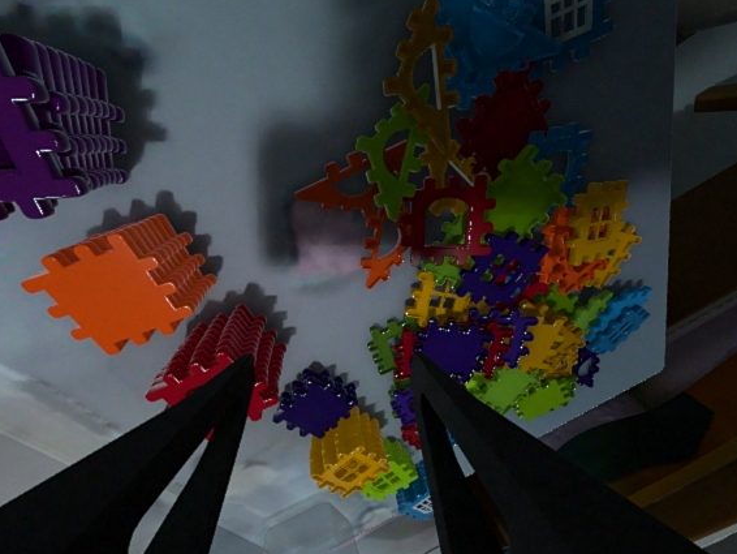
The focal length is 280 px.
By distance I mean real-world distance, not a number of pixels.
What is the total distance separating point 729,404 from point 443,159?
1.586 feet

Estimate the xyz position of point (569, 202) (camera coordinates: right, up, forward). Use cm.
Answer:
(13.8, 5.4, 20.2)

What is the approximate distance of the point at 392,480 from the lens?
0.293 m

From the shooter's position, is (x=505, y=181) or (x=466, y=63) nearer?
(x=466, y=63)

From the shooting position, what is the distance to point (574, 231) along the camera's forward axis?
19.6 centimetres

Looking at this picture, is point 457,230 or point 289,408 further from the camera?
point 289,408

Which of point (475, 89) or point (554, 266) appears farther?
point (554, 266)

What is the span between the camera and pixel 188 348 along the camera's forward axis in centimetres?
15.6

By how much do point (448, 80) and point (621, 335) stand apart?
0.938 feet

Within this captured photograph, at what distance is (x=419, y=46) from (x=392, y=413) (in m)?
0.272

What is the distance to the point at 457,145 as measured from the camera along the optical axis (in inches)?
6.33

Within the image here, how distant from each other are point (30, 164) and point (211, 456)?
0.108 meters

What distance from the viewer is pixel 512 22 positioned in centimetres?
13.3

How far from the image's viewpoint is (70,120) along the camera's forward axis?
0.096m

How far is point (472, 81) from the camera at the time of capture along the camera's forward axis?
14.5cm

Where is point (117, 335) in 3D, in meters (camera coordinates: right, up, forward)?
(-0.123, -0.027, 0.129)

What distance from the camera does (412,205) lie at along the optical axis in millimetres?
166
